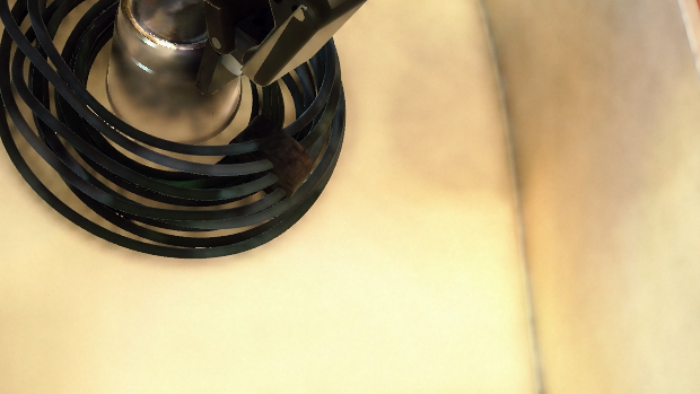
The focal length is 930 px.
> Determine the distance from point (45,220) to the black cable coil seen at (296,155).
Measured in 3D, the distance from point (45,220) to the black cable coil seen at (296,155) is 116 millimeters.
> Tell me how far it is between point (451,286) and point (675,34).
From point (451,286) to point (675,34) it is 161 millimeters.
> Could you check which is nearer to the camera, point (107,204) or point (675,34)?
Comparing how far point (107,204) and point (675,34) are from the camera, the nearer is point (675,34).
> camera to the black cable coil seen at (296,155) distance pls
The black cable coil seen at (296,155) sits 410 millimeters from the camera.
> Tell me the distance from the viewpoint to point (9,134).
The z-distance from the camera to point (9,134) is 416 millimeters.
> Point (107,204) and point (9,134): distance?
The straight-line distance between point (107,204) and point (9,134) is 60 millimeters.
> Range to point (45,220)?
From the lens, point (45,220) is about 414 millimeters away.
> Estimate depth: point (365,102).
The distance from the camera to point (365,102) is 467 millimeters.
